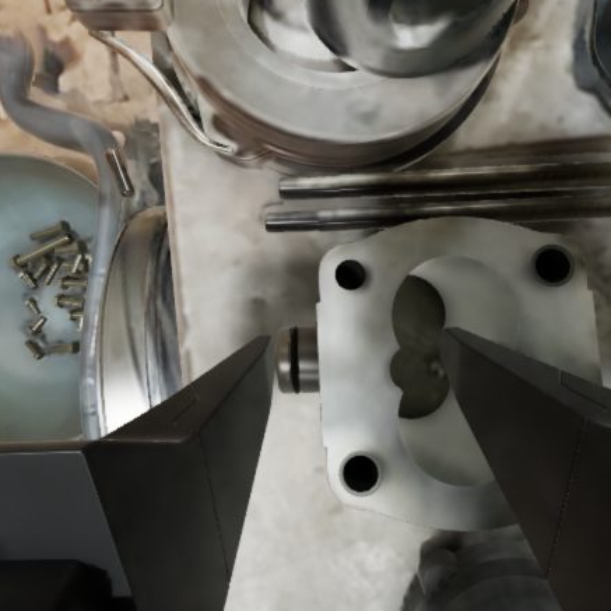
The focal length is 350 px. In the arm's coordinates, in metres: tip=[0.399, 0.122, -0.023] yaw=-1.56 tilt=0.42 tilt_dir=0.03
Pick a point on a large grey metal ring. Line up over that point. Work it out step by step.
Large grey metal ring: pixel (406, 120)
Where the gripper would land: (354, 343)
Error right in the image: about 0.031 m
Error up in the image: about 0.095 m
Image right, in the arm's axes = (cos(yaw), sin(yaw)) = (cos(-1.56), sin(-1.56)) = (0.011, -1.000)
Image up, in the arm's axes = (-sin(yaw), cos(yaw)) = (1.000, 0.011)
Move = error right * image right + error up * image up = 0.031 * (0.011, -1.000) + 0.095 * (1.000, 0.011) = (0.095, -0.030) m
New position = tip + move = (0.399, 0.122) + (0.095, -0.030) = (0.494, 0.092) m
Length of the move = sqrt(0.095^2 + (-0.030)^2) = 0.100 m
Lined up to begin with (within 0.02 m)? 0.100 >= 0.02, so no
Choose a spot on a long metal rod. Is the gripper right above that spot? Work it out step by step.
Long metal rod: pixel (520, 207)
Where the gripper would land: (354, 343)
Error right in the image: about 0.091 m
Error up in the image: about 0.059 m
Image right, in the arm's axes = (cos(yaw), sin(yaw)) = (cos(-1.56), sin(-1.56)) = (0.011, -1.000)
Image up, in the arm's axes = (-sin(yaw), cos(yaw)) = (1.000, 0.011)
Move = error right * image right + error up * image up = 0.091 * (0.011, -1.000) + 0.059 * (1.000, 0.011) = (0.060, -0.090) m
New position = tip + move = (0.399, 0.122) + (0.060, -0.090) = (0.459, 0.032) m
Length of the move = sqrt(0.060^2 + (-0.090)^2) = 0.108 m
Lined up (within 0.02 m)? 0.108 >= 0.02, so no
